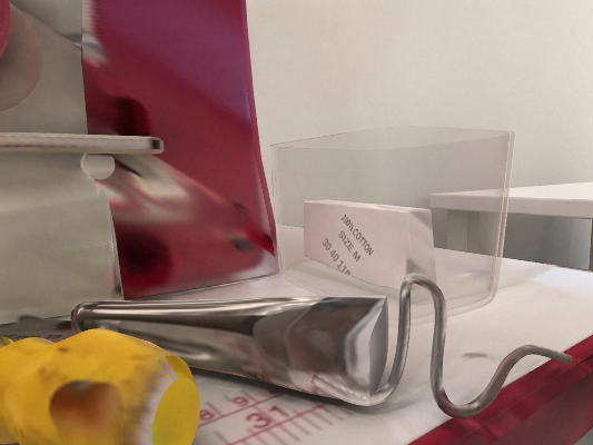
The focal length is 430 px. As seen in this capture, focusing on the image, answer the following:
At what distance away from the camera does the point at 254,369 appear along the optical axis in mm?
109

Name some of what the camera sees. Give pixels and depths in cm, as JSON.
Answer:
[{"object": "cream reverse lever", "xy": [105, 144], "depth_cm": 15.1}]

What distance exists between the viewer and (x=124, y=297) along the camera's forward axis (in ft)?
0.612

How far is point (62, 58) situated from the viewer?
0.163 meters

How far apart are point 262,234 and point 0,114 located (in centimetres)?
12.7

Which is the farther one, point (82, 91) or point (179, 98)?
point (179, 98)

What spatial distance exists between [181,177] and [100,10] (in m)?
0.074

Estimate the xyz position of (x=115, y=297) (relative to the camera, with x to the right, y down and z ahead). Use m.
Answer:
(-0.078, 0.032, 0.181)

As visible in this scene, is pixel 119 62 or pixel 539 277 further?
pixel 539 277

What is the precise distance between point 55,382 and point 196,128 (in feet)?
0.469

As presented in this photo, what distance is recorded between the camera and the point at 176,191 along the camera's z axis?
0.642ft

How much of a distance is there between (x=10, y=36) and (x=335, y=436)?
0.170 meters

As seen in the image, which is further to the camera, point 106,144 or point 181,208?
point 181,208

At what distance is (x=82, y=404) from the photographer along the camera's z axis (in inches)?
2.79

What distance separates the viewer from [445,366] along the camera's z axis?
0.128 meters

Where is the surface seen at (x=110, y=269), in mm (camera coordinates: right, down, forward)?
(-79, 20, 180)

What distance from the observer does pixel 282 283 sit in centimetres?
22.3

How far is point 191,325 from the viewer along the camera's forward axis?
118mm
